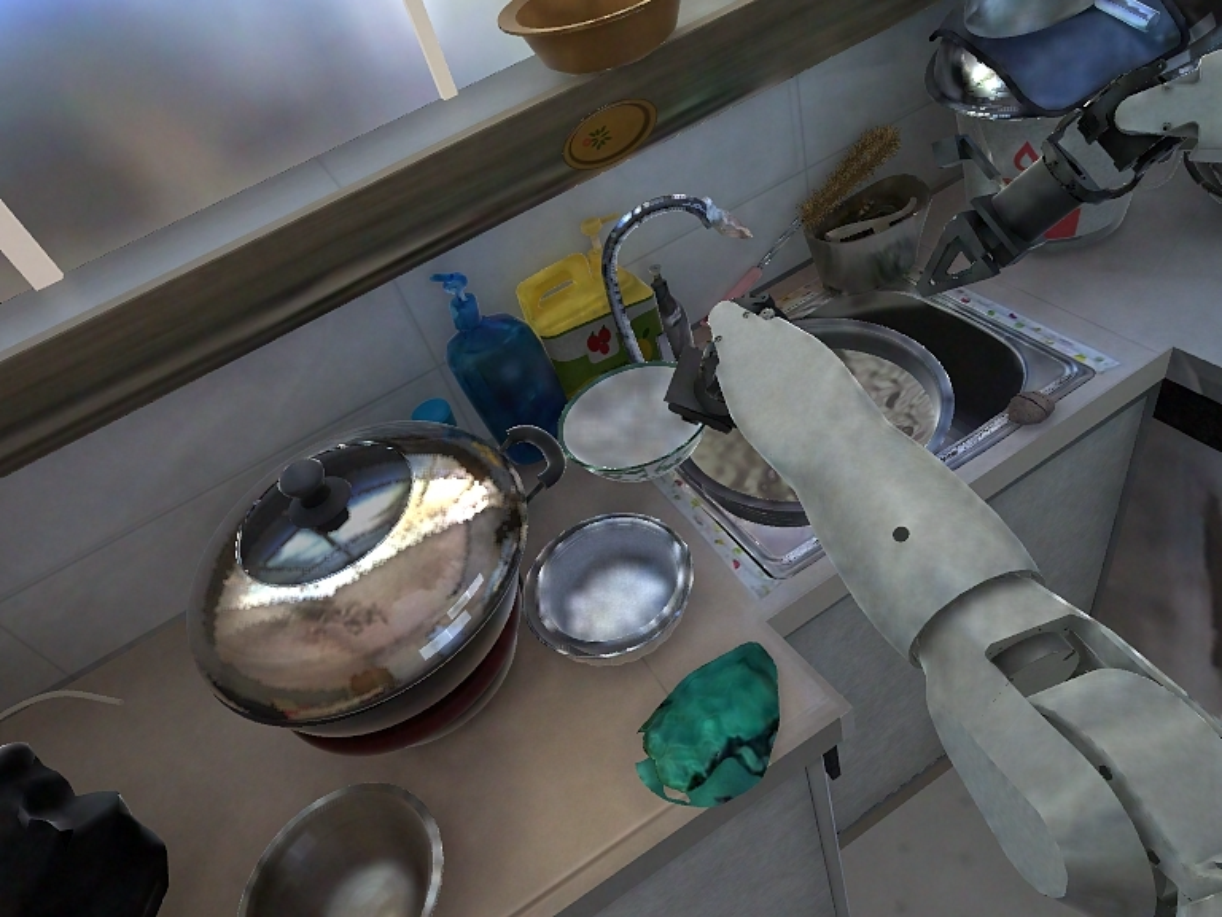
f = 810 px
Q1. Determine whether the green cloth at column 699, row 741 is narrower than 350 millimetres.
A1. yes

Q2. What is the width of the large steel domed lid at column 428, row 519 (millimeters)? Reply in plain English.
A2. Somewhere near 232 millimetres.

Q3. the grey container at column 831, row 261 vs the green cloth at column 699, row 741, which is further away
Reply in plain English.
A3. The grey container.

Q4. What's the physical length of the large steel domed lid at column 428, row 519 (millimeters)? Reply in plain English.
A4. About 329 millimetres.

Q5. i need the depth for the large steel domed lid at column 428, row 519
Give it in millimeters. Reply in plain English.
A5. Close to 715 millimetres.

